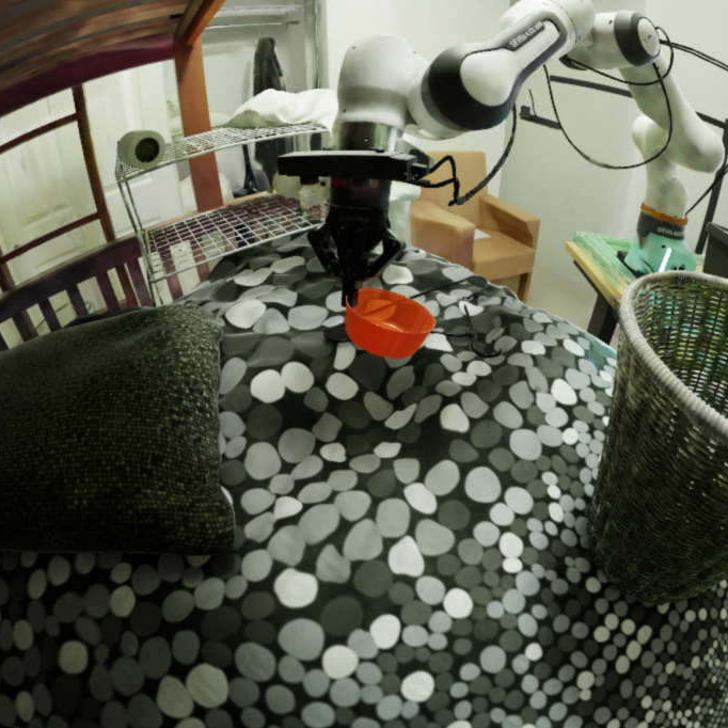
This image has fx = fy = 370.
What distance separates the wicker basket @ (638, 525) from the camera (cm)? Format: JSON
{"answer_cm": 21.9}
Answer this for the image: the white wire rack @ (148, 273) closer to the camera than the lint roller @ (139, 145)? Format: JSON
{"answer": false}
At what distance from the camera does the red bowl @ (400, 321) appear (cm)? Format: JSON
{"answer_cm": 52.1}
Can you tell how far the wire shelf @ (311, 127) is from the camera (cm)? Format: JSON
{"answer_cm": 59.2}
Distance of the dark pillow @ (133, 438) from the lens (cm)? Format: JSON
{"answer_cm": 33.9}
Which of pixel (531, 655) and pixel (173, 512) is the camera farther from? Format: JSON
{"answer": "pixel (173, 512)"}
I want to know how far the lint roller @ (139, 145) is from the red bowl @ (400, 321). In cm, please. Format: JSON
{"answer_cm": 47.8}
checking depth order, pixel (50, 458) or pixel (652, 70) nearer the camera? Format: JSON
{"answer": "pixel (50, 458)"}
